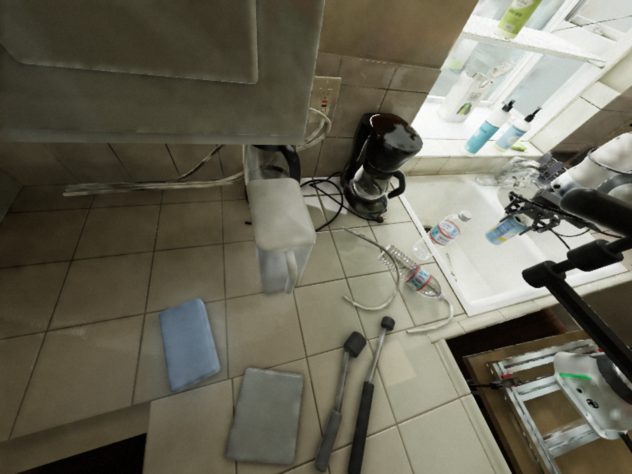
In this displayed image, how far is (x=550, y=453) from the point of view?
59.2cm

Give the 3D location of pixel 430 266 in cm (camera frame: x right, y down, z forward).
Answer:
(35.8, 9.1, 67.2)

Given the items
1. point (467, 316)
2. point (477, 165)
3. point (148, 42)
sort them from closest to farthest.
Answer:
point (148, 42) → point (467, 316) → point (477, 165)

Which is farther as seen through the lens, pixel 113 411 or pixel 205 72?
pixel 113 411

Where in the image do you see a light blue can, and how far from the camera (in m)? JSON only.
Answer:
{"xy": [495, 234], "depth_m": 0.788}

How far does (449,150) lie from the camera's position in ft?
2.98

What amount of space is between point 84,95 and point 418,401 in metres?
0.69

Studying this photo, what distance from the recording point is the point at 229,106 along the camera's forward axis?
21.5 cm

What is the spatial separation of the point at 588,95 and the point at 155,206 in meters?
1.70

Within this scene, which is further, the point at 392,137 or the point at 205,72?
the point at 392,137

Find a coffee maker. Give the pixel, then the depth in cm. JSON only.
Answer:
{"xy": [397, 148], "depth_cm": 52.5}

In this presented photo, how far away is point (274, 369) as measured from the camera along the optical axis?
45.1 centimetres

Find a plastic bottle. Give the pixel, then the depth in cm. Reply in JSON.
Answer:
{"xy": [427, 281], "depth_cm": 56.9}

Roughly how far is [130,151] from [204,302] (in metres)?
0.44

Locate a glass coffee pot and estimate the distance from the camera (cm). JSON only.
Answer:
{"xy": [375, 181], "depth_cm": 65.3}

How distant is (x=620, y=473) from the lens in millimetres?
631

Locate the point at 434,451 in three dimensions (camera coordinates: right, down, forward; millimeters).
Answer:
(236, 425, 427)

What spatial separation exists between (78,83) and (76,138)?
78mm

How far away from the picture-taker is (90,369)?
398mm

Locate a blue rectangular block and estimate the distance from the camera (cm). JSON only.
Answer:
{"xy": [188, 325], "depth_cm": 42.5}

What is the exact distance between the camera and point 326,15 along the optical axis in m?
0.43

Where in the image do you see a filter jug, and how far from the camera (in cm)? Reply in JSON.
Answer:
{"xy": [286, 231], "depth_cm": 36.3}

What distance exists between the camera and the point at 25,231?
506 millimetres
